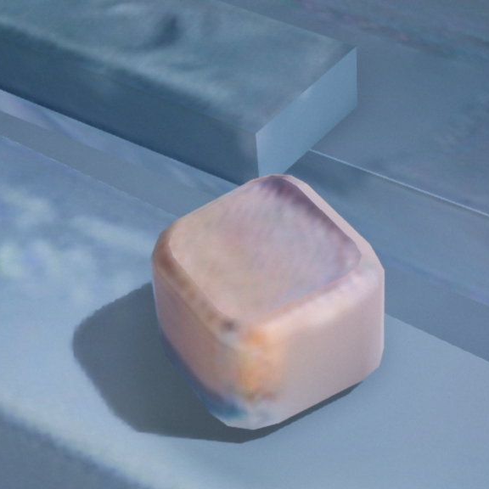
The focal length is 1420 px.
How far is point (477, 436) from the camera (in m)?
0.327
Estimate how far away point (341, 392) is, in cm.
34.0
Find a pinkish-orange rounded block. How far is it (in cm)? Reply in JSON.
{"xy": [222, 279], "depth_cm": 31.9}
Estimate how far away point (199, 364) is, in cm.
32.2
